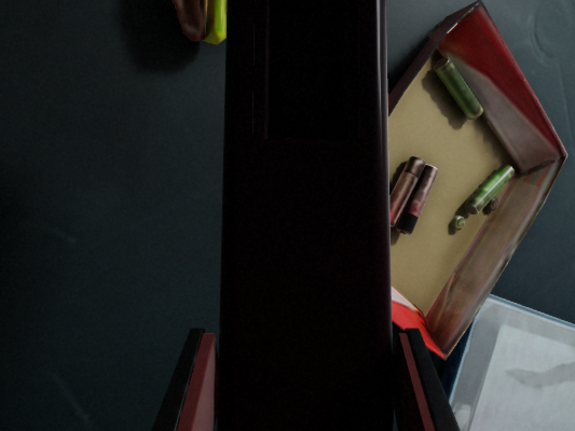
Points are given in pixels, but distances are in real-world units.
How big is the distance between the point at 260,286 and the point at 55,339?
0.420ft

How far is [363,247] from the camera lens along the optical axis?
0.368 feet

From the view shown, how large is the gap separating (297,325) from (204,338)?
24 mm

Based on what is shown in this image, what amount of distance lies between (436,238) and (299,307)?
0.195m

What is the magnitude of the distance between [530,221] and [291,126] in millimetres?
226

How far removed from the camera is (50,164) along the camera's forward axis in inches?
7.14

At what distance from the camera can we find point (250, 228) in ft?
0.373

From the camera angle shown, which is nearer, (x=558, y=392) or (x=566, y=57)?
(x=566, y=57)

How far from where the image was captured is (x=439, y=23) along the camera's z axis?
0.856ft

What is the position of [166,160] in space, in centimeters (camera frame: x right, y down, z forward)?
(-5.6, -2.6, 20.1)

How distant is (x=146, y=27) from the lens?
190mm

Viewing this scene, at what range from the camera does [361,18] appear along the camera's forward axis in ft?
0.390

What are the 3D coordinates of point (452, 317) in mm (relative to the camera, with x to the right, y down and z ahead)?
(107, 66, 276)

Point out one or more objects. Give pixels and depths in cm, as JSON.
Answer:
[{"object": "green battery", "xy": [466, 100], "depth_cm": 26.3}]

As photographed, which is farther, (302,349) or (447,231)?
(447,231)

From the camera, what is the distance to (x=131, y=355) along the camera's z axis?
206 millimetres

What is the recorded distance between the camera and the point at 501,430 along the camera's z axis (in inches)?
12.33

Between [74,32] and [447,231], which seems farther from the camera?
[447,231]
